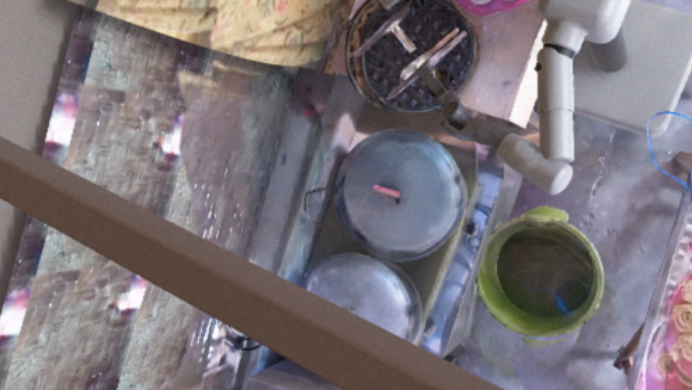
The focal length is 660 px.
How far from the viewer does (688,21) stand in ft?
8.022

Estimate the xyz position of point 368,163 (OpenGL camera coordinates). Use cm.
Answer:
(8.2, 11.4, -237.3)

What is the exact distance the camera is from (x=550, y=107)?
164.5 cm

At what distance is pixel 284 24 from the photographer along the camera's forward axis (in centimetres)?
206.3

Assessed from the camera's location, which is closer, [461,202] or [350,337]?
[350,337]

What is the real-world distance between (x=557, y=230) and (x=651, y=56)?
786 mm

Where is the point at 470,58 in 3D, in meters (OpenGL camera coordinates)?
(0.394, 0.431, -2.048)

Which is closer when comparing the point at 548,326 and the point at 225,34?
the point at 225,34

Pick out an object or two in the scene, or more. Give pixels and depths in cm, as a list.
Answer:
- green bucket [562, 268]: 274.3 cm
- steamer lid [418, 204]: 227.5 cm

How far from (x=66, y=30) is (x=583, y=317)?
204.2cm

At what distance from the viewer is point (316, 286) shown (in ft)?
8.123

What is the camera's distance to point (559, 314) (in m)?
2.745

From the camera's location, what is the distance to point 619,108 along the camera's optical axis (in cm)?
254.7

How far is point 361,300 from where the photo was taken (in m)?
2.373

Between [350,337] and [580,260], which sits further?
[580,260]

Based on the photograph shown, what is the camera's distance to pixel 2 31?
145.7 cm

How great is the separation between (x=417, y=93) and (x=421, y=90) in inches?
0.65

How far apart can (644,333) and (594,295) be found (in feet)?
2.141
